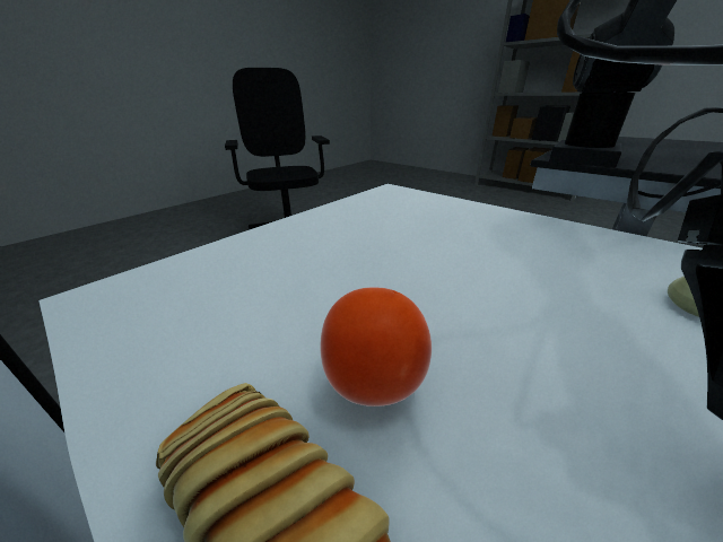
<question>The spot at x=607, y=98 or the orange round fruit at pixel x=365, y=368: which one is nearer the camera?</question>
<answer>The orange round fruit at pixel x=365, y=368</answer>
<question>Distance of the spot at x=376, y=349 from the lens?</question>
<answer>Roughly 16.8 cm</answer>
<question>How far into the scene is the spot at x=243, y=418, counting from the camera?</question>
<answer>Roughly 15.1 cm</answer>
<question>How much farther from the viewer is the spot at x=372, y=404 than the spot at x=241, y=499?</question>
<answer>Roughly 6.5 cm</answer>
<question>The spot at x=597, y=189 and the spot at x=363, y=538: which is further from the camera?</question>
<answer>The spot at x=597, y=189</answer>
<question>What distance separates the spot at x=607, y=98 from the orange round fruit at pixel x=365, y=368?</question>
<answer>Roughly 56.0 cm</answer>
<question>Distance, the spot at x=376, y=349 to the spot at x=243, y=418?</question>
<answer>Roughly 7.6 cm</answer>
